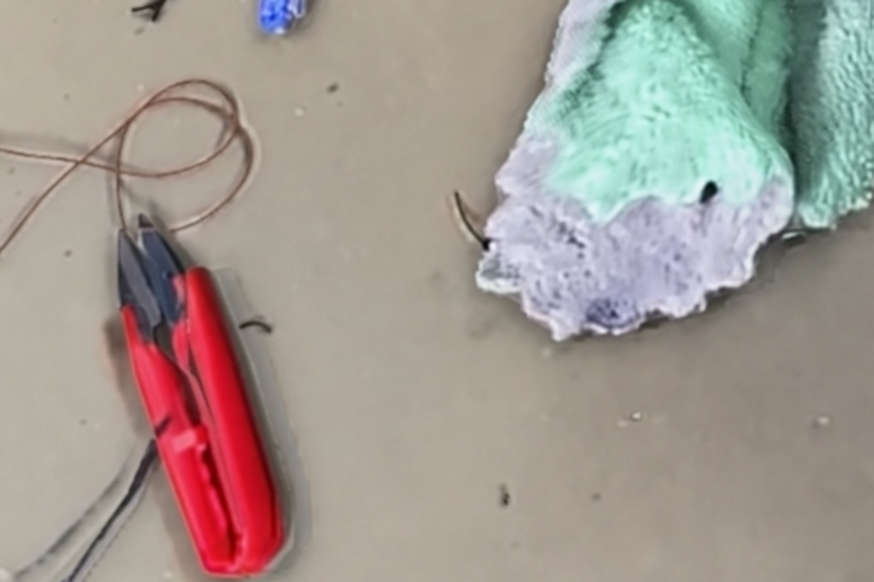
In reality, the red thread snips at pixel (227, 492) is three centimetres wide.
